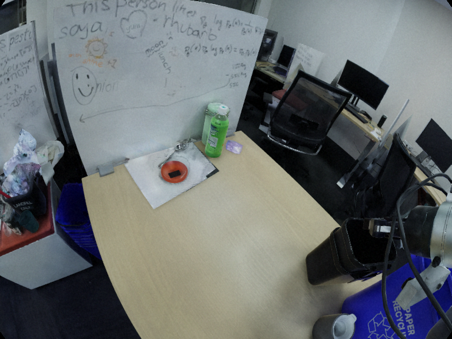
Check whether the width of the green bottle is under 3 cm.
=> No
